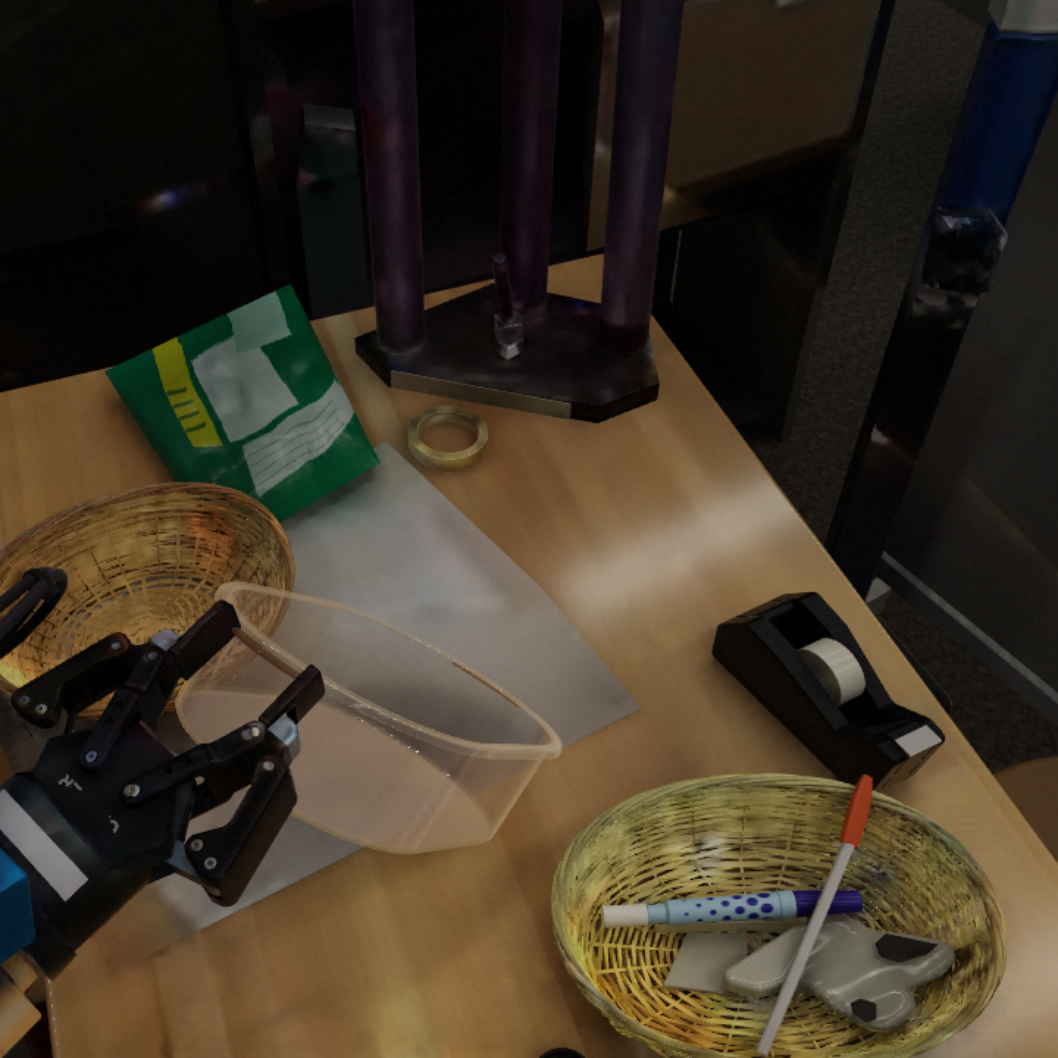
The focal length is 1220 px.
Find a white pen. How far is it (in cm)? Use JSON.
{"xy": [863, 792], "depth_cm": 69.1}
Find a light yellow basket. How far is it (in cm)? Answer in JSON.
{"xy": [610, 832], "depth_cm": 70.4}
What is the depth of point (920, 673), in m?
1.796
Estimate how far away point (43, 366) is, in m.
1.593
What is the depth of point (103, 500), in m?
0.907
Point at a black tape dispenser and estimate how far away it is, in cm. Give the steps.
Pixel: (786, 667)
Edges: (750, 609), (914, 774)
Size in pixels = sqrt((914 - 750)**2 + (774 - 609)**2) = 233 px
True size ~ 14.0 cm
Distance from the camera = focal length * true size / size in pixels = 1220 * 14.0 / 233 = 73.3 cm
